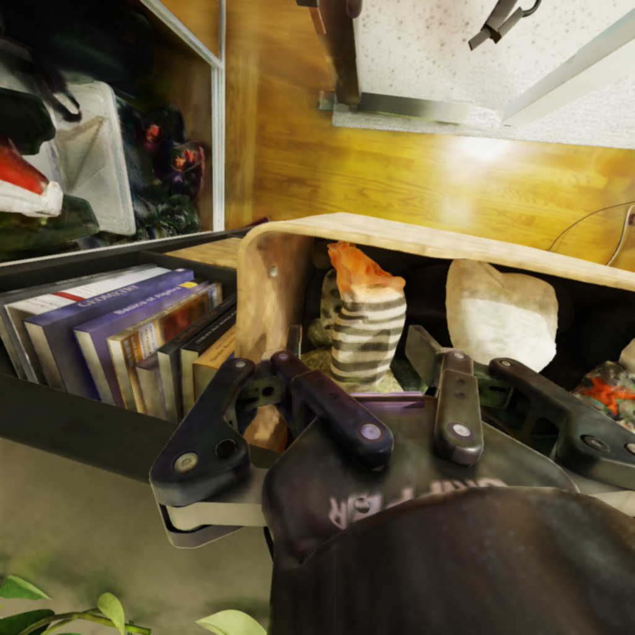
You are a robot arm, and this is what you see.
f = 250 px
<question>The green trailing plant seen at x=18, y=625 is how far from the camera?
Options: 215 mm | 945 mm | 451 mm | 103 mm</question>
<answer>215 mm</answer>
<question>What distance is the spot at pixel x=215, y=441 from the camera at?
Options: 112 mm | 30 mm | 72 mm | 46 mm</question>
<answer>72 mm</answer>
<question>Given the spot at pixel x=66, y=386 and the spot at pixel x=218, y=533, return the one closer to the camera.
Options: the spot at pixel x=66, y=386 | the spot at pixel x=218, y=533</question>
<answer>the spot at pixel x=218, y=533</answer>
<question>depth of the spot at pixel x=84, y=368
Options: 1446 mm | 531 mm | 876 mm | 322 mm</question>
<answer>322 mm</answer>
<question>From where this photo was taken, how far away is the spot at pixel x=226, y=358?
Options: 558 mm | 148 mm | 287 mm | 76 mm</question>
<answer>287 mm</answer>
<question>What's the distance between the spot at pixel x=218, y=533 and the spot at pixel x=84, y=368?
Options: 366 mm | 601 mm | 986 mm | 223 mm</question>
<answer>366 mm</answer>
<question>Camera distance of the spot at pixel x=255, y=142?
Options: 1363 mm | 820 mm</question>
<answer>1363 mm</answer>
<question>How much distance separates the camera from the spot at pixel x=21, y=83?
Options: 1074 mm | 3333 mm | 1892 mm</question>
<answer>1074 mm</answer>
